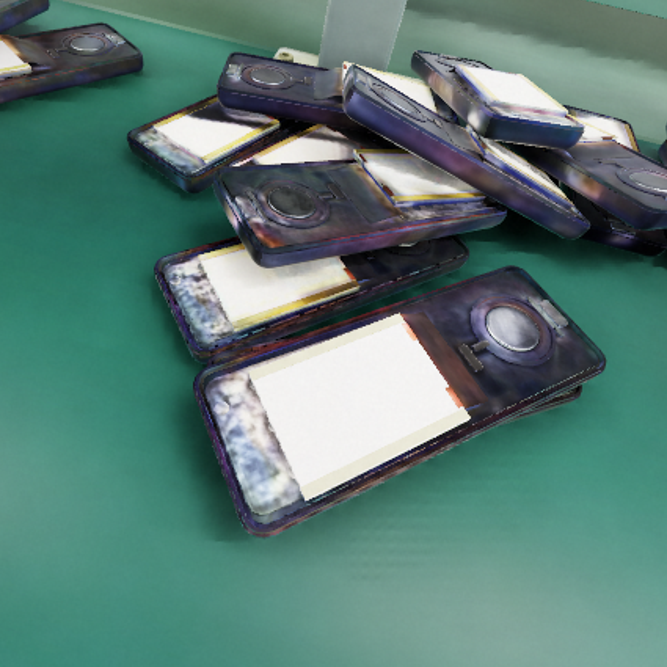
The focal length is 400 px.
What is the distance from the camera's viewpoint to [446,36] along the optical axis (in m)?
0.332

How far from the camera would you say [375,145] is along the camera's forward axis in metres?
0.206

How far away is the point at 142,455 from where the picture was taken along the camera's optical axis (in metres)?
0.112

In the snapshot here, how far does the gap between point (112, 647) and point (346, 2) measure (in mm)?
279

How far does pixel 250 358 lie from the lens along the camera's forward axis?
0.364 ft

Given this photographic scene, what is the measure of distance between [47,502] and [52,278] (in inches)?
3.19

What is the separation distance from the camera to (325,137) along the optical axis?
19.7 cm

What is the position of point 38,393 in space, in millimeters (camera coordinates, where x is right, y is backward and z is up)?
(-90, -116, -18)

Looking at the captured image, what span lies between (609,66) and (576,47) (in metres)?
0.034

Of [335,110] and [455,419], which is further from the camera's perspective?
[335,110]

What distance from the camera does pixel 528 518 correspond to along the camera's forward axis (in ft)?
0.400

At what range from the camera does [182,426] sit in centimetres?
11.9

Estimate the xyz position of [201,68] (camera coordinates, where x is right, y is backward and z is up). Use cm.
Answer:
(-8.1, -24.4, 16.1)

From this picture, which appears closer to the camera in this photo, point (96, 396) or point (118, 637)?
point (118, 637)

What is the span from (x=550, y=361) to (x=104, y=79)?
0.258m

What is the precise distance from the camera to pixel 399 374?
0.109 metres

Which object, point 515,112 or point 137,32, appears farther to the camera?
point 137,32
